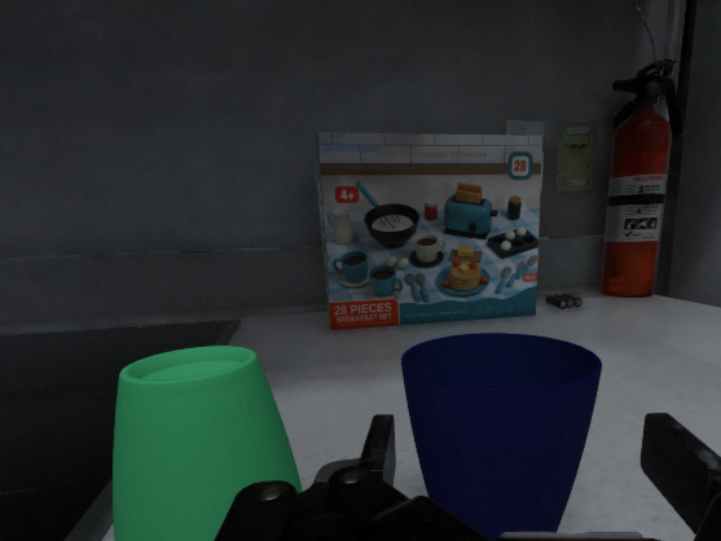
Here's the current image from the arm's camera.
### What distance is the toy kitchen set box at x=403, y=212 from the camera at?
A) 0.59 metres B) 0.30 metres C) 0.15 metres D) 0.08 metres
A) 0.59 metres

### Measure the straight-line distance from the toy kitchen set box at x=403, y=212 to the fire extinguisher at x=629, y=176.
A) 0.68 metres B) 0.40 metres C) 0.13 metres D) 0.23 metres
B) 0.40 metres

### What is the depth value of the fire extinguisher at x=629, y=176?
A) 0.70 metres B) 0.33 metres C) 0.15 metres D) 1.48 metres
A) 0.70 metres

